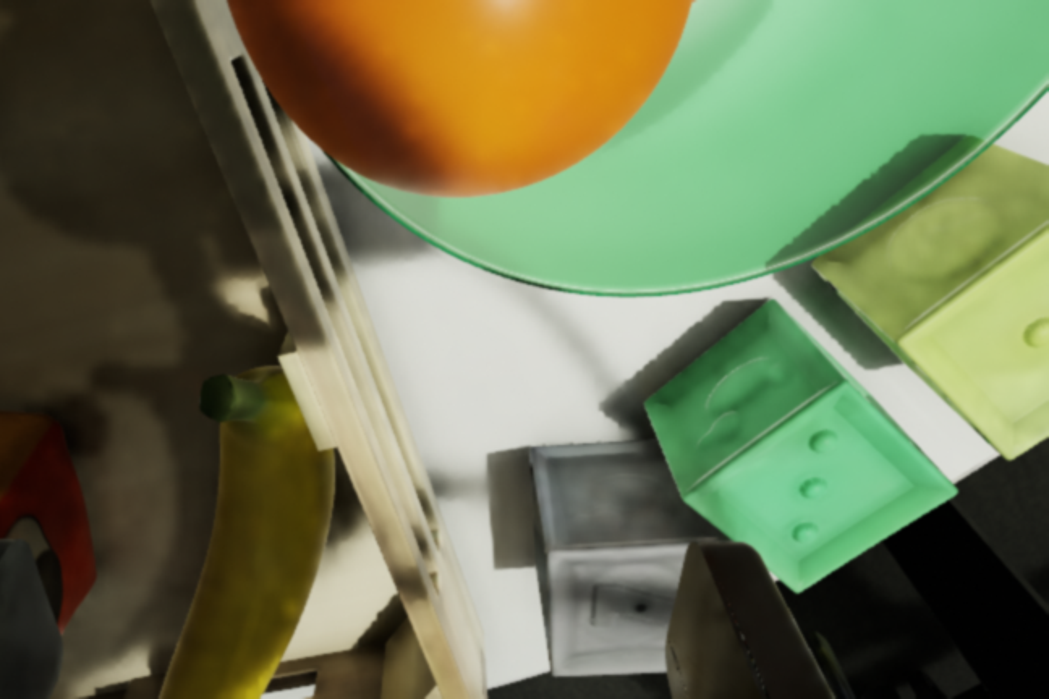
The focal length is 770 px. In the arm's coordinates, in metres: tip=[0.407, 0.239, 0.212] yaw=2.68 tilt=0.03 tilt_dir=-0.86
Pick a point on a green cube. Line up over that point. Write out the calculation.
Green cube: at (808, 486)
Spot straight below the gripper: (418, 195)
Offset right in the picture ≈ 0.111 m
Offset up in the picture ≈ -0.066 m
Picture right, in the arm's axes = (cos(yaw), sin(yaw)) = (cos(2.68), sin(2.68)) = (-0.895, 0.445)
Picture up, in the arm's axes = (-sin(yaw), cos(yaw)) = (-0.445, -0.895)
Move = offset right × picture right + offset up × picture up = 0.111 × (-0.895, 0.445) + (-0.066) × (-0.445, -0.895) = (-0.070, 0.108) m
New position = tip + move = (0.407, 0.239) + (-0.070, 0.108) = (0.337, 0.347) m
Length of the move = √((-0.070)² + 0.108²) = 0.129 m
Already lined up (within 0.02 m)? 0.129 ≥ 0.02, so no
